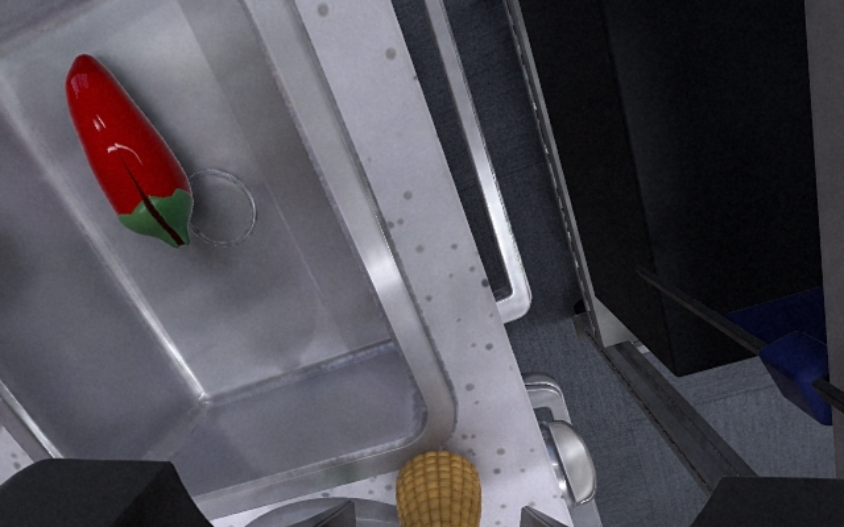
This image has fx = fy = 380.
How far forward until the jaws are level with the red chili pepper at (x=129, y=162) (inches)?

2

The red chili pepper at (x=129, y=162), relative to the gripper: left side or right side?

left

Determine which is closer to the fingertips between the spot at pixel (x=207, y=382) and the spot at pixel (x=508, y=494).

spot at pixel (x=508, y=494)

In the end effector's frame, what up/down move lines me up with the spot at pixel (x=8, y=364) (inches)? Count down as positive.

-2

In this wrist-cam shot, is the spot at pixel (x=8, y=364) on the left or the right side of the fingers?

left

